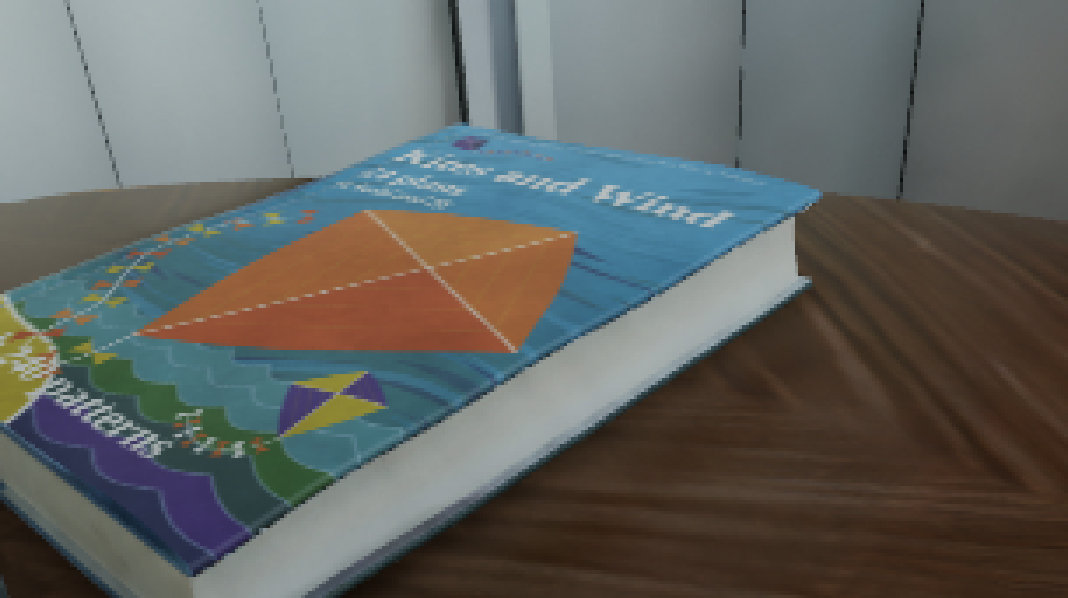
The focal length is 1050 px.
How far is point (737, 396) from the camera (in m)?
0.283
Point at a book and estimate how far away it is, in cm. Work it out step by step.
Location: (502, 271)
Opposite edges: (21, 520), (794, 233)
Size in the image = √((794 − 21)² + (520 − 233)²) = 825 px
Physical size ≈ 23.7 cm
Distance from the camera = focal length × physical size / size in the image = 1050 × 23.7 / 825 = 30.2 cm
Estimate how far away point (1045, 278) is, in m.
0.329
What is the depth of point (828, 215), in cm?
38.9
